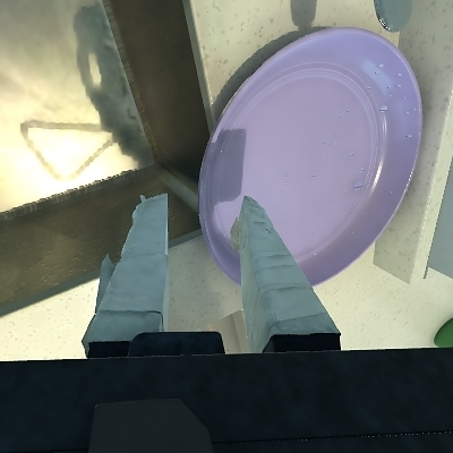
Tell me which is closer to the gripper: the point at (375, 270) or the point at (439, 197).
The point at (439, 197).
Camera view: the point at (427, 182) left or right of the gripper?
Right.
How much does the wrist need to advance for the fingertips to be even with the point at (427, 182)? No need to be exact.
7 cm.
